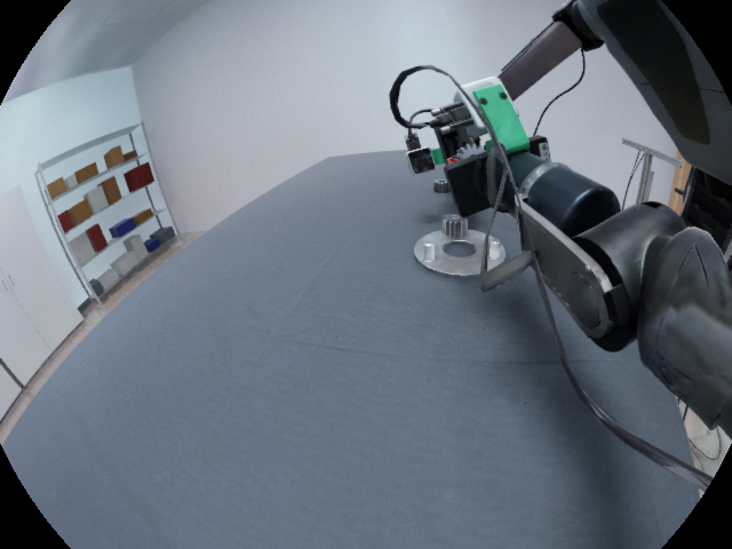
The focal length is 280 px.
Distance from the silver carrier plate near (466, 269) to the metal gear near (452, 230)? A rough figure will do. 9 centimeters
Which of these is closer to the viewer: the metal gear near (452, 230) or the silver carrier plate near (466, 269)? The silver carrier plate
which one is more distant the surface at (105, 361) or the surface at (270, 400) The surface at (105, 361)
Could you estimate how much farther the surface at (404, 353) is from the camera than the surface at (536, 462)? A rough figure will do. 12 centimeters
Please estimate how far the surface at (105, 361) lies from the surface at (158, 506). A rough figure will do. 28 centimeters
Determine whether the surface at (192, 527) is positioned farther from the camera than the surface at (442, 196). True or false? False
